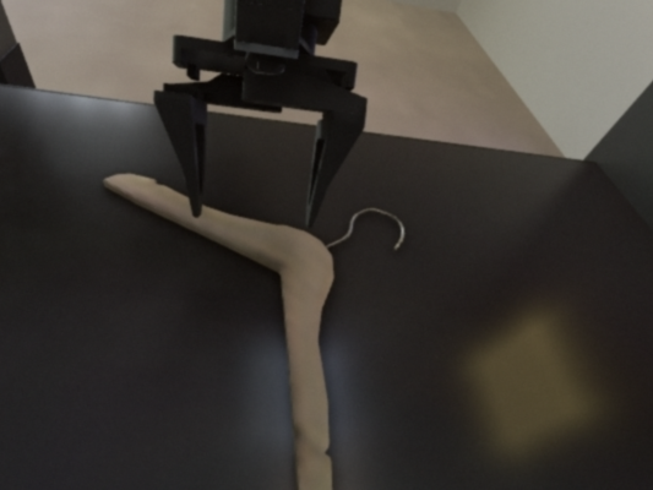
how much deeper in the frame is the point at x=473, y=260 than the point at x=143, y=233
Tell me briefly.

The gap is 0.061 m.

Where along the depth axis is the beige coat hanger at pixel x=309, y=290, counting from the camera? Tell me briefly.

The depth is 0.308 m.

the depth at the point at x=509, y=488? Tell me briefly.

Looks like 0.254 m.

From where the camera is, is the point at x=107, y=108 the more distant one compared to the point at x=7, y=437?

yes

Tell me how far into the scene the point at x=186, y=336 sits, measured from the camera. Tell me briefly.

Somewhere near 0.271 m.

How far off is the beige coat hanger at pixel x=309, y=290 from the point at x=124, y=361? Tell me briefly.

0.138 m

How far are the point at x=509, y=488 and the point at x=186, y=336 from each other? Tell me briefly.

I get 0.233 m.

